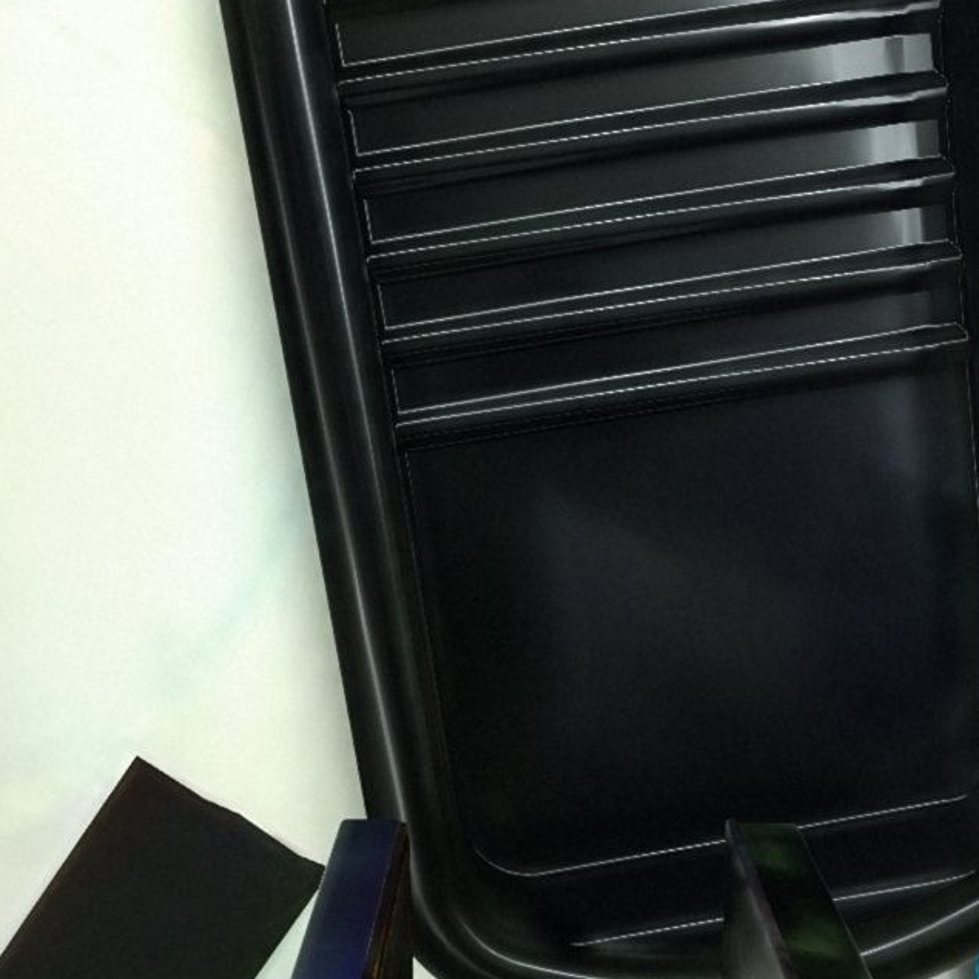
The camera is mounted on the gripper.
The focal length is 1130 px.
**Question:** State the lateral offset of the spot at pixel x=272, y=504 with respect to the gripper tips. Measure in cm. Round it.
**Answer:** My estimate is 6 centimetres left.

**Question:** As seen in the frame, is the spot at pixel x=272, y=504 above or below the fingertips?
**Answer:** In the frame, the spot at pixel x=272, y=504 is above the fingertips.

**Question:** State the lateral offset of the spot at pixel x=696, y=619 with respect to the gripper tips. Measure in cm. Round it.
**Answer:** My estimate is 3 centimetres right.

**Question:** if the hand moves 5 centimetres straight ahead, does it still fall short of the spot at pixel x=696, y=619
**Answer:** Yes

